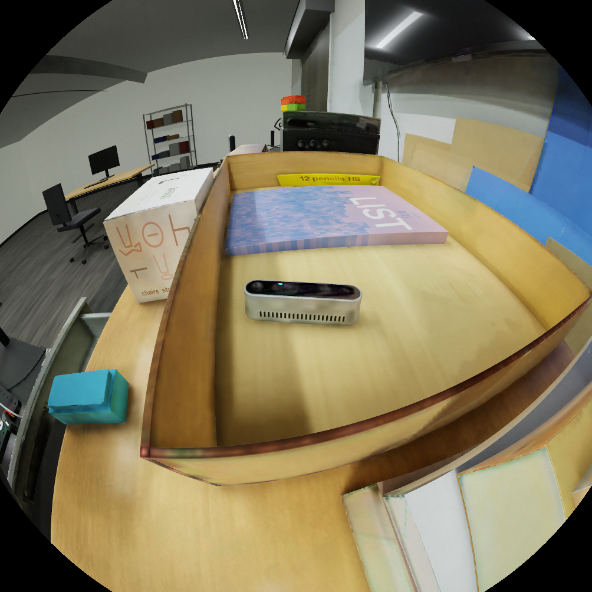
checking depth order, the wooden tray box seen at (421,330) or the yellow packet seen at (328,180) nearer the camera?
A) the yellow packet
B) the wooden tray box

B) the wooden tray box

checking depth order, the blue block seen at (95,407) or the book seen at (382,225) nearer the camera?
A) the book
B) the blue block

B) the blue block

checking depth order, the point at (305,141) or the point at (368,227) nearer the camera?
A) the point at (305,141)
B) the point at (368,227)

B) the point at (368,227)

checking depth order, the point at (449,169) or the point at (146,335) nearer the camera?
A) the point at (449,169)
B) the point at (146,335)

B) the point at (146,335)

